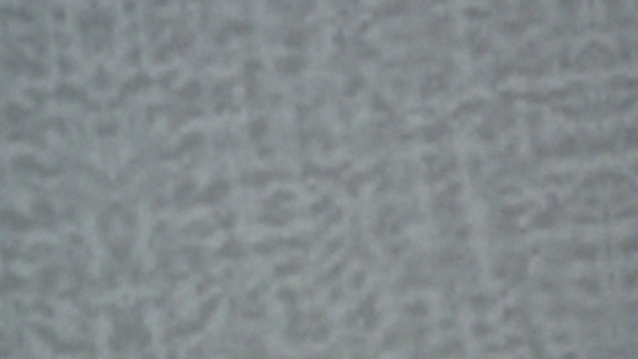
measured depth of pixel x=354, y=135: 11.9 inches
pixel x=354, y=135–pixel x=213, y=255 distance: 0.8 inches
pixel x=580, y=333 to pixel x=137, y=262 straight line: 2.1 inches
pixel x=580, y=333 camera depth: 12.4 inches
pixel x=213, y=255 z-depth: 11.8 inches
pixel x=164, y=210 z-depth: 11.7 inches
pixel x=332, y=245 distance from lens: 12.0 inches
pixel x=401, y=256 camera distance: 12.1 inches
